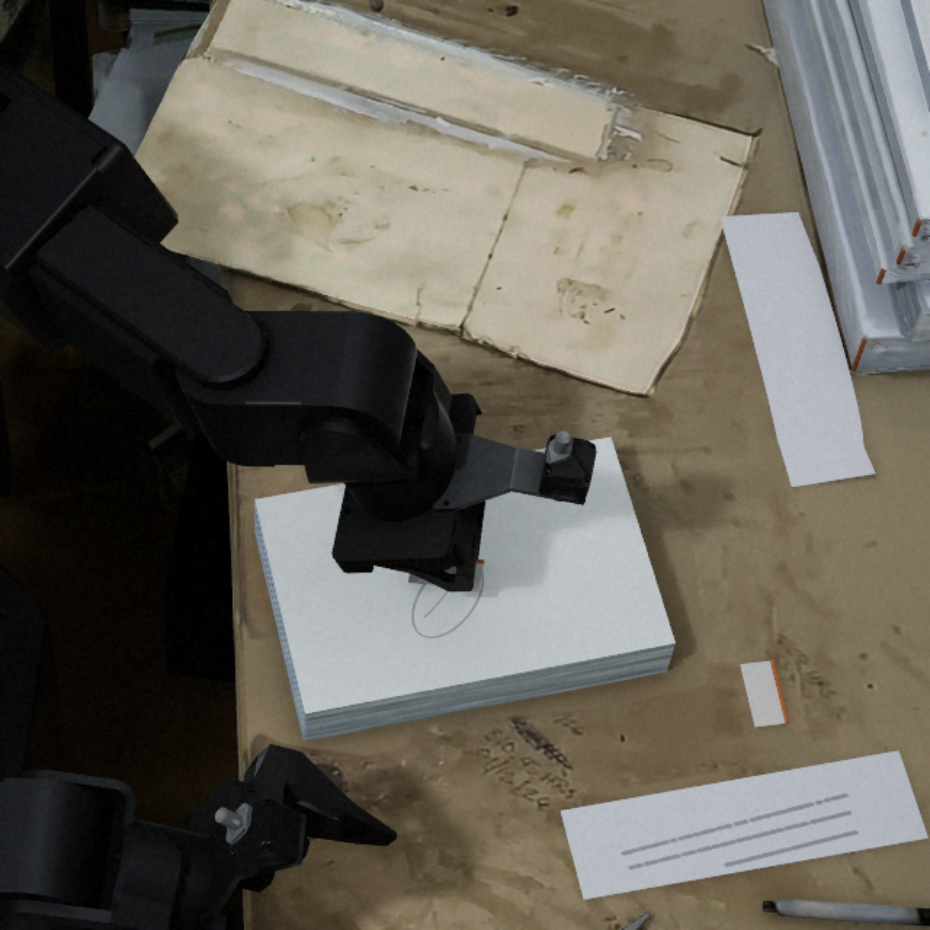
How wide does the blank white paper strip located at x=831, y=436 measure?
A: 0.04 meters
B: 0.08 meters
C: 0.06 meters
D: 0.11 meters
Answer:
C
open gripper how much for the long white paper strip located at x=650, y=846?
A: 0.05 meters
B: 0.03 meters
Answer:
A
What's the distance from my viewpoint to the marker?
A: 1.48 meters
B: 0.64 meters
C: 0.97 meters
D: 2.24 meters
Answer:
A
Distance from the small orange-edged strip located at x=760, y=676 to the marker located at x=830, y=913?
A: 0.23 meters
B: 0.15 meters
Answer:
B
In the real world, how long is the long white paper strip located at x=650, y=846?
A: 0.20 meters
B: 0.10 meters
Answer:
A
